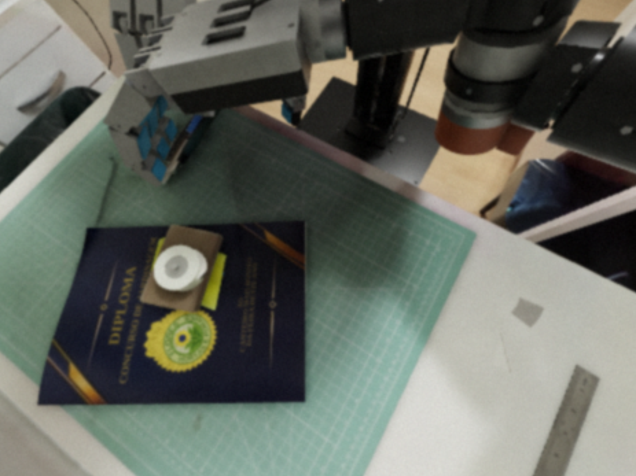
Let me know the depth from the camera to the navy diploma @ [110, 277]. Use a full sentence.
The photo places the navy diploma @ [110, 277] at a depth of 33.0 cm.
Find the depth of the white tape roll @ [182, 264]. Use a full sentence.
From the viewpoint of this photo, the white tape roll @ [182, 264] is 29.4 cm away.
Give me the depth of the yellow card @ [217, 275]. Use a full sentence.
The yellow card @ [217, 275] has a depth from the camera of 32.1 cm.
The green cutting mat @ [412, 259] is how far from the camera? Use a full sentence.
The green cutting mat @ [412, 259] appears at a camera distance of 31.8 cm.
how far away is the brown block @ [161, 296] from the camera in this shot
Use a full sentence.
From where the picture was taken, the brown block @ [161, 296] is about 30.2 cm away.
